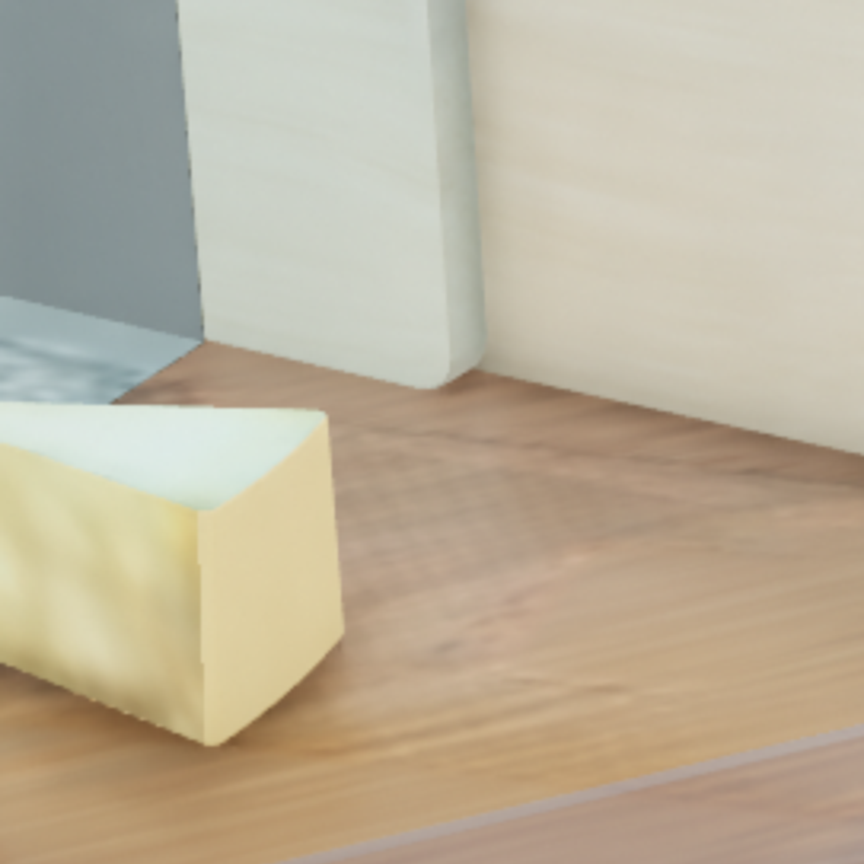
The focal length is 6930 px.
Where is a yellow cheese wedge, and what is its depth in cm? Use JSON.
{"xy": [103, 549], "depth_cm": 91.1}
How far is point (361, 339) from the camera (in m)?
1.016
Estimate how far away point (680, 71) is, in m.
0.980
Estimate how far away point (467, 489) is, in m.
0.982
